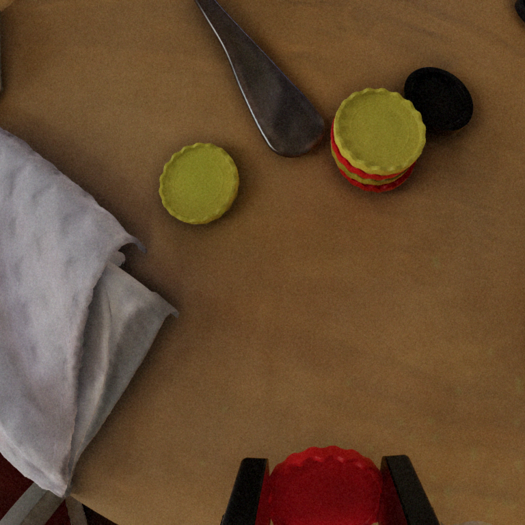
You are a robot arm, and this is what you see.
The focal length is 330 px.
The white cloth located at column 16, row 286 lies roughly 13.5 centimeters from the fingertips.
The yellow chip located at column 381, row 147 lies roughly 10.5 centimeters from the fingertips.
